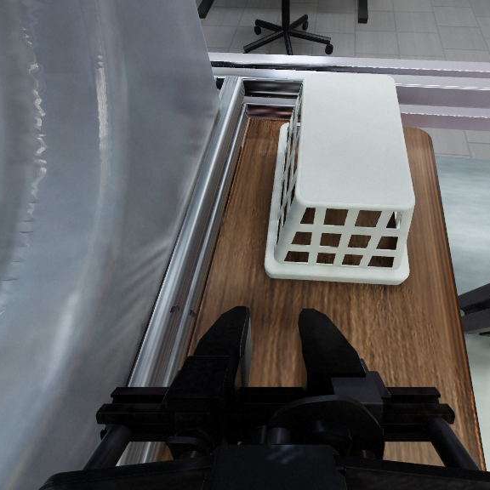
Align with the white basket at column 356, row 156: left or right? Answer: Right.
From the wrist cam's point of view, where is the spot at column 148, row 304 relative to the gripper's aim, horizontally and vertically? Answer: 2.5 inches left and 0.2 inches up, roughly.
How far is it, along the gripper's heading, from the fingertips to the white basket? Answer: About 1.7 inches, forward only.
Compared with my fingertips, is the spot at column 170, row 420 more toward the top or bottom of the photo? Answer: The spot at column 170, row 420 is closer to the bottom edge than the fingertips.
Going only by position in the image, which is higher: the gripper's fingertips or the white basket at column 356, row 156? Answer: The white basket at column 356, row 156 is higher in the image.
